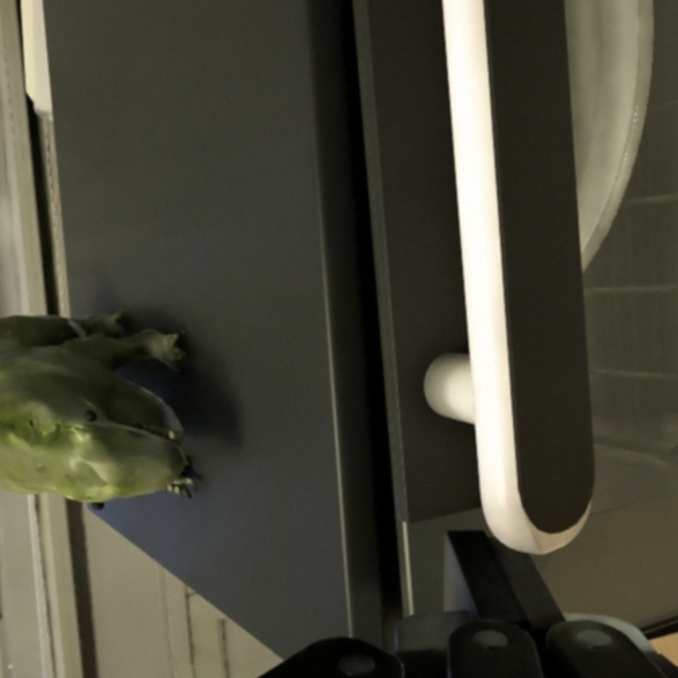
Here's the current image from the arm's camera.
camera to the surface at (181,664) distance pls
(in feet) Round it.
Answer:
~5 ft
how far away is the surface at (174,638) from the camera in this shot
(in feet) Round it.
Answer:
~5 ft
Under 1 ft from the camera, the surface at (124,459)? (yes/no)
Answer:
yes
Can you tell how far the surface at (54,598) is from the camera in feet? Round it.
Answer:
~5 ft
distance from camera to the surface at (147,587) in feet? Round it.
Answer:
~5 ft
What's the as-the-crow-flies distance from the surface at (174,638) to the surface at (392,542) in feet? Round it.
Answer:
~5 ft
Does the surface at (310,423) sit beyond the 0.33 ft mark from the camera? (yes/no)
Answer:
yes
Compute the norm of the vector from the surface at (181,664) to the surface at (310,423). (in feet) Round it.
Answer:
~5 ft
